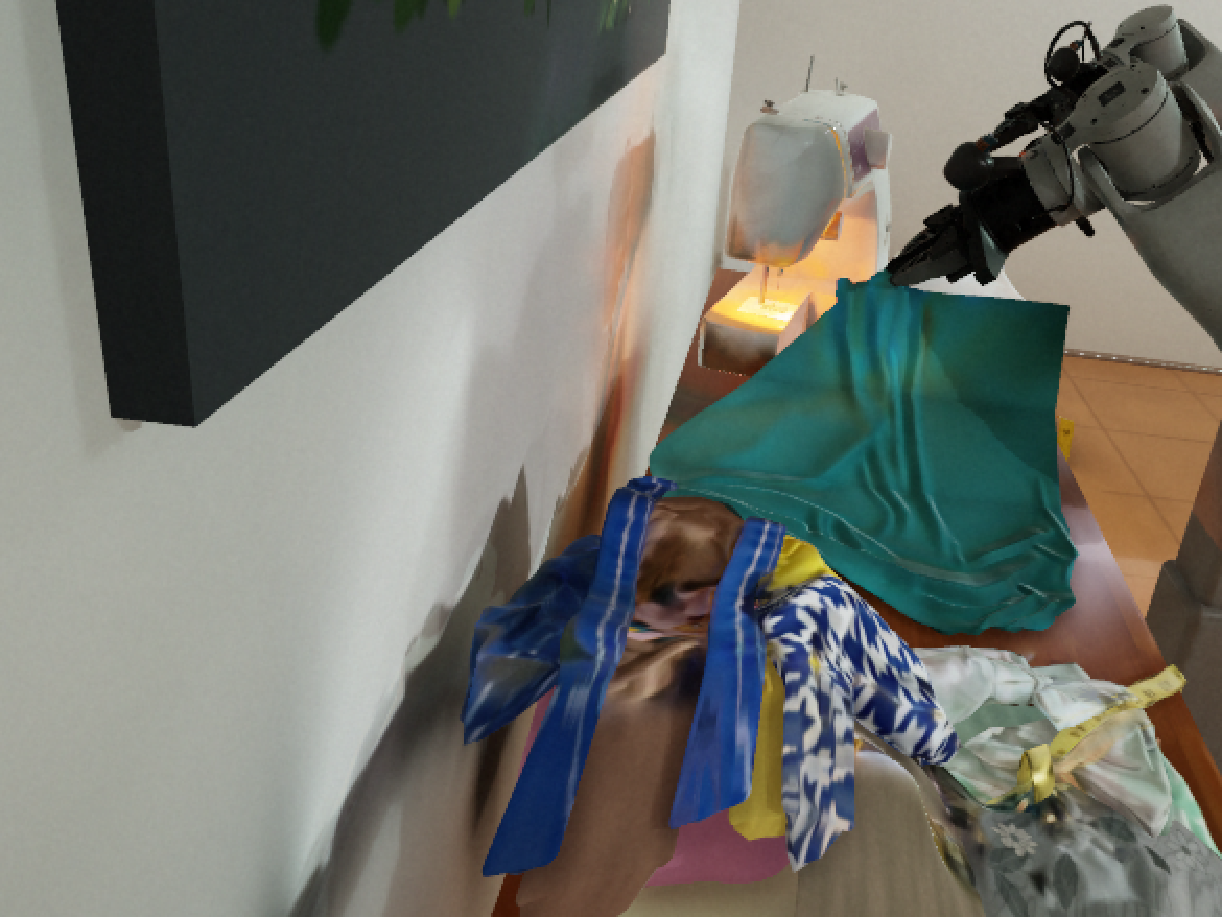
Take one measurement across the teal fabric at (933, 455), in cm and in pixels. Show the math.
Actual span ≈ 35.2 cm
Edge pixels: (702, 410), (1058, 480)
Apparent span = √((1058 − 702)² + (480 − 410)²) = 363 px
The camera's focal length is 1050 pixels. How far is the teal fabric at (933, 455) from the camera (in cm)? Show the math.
Depth = focal length × actual span ÷ apparent span = 1050 × 35.2 ÷ 363 = 101.8 cm
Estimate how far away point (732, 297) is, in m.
1.181
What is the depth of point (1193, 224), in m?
0.870
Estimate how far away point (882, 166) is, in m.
1.224
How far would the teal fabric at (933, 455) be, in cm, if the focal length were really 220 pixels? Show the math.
Depth = focal length × actual span ÷ apparent span = 220 × 35.2 ÷ 363 = 21.3 cm
